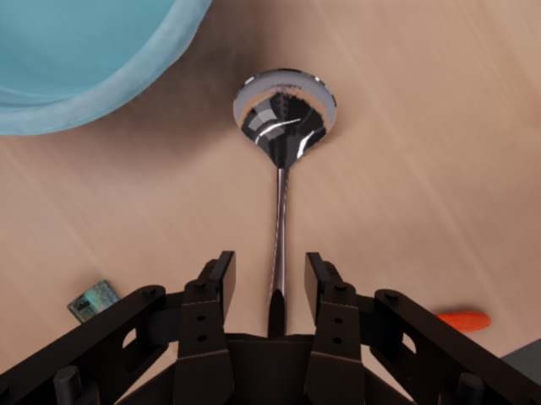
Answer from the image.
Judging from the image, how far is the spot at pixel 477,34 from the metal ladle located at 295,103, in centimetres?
Looks like 14.4 cm.
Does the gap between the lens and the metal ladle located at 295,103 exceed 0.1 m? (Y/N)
Y
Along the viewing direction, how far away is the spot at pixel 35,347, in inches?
I'd say 11.1 in.
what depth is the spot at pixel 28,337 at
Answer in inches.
Around 11.1 in.
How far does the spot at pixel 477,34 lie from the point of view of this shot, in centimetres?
Its depth is about 20.5 cm.
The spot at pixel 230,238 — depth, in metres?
Close to 0.247 m.
